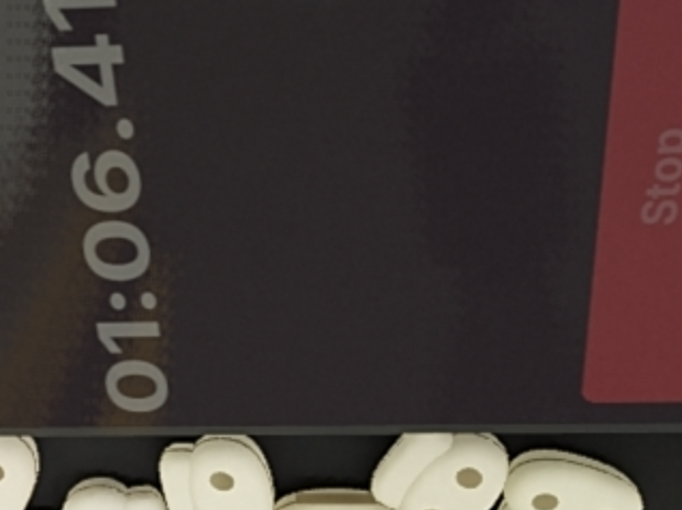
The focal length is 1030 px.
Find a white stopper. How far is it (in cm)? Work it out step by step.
Location: (213, 502)
Endpoints: (165, 491), (274, 491)
Size in pixels = 274 - 165 = 109 px
Real size ≈ 1.6 cm
Depth = focal length × real size / size in pixels = 1030 × 1.6 / 109 = 15.1 cm
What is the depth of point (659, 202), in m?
0.120
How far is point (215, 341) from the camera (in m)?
0.133
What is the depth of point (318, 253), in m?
0.126
